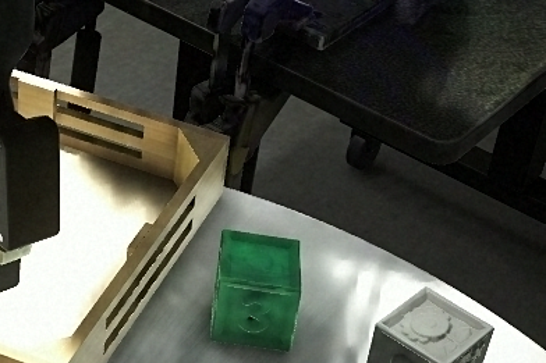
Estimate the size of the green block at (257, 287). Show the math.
Physical span ≈ 7.4 cm
Edge pixels: (250, 346), (265, 235)
Apparent span = √((265 - 250)² + (346 - 235)²) = 112 px
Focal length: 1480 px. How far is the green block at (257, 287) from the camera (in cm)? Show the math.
Distance = focal length × physical span / apparent span = 1480 × 7.4 / 112 = 97.8 cm
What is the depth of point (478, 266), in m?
2.230
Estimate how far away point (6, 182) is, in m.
0.628
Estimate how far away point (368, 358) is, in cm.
93.1
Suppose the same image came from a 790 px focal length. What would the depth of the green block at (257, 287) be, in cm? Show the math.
Distance = focal length × physical span / apparent span = 790 × 7.4 / 112 = 52.2 cm
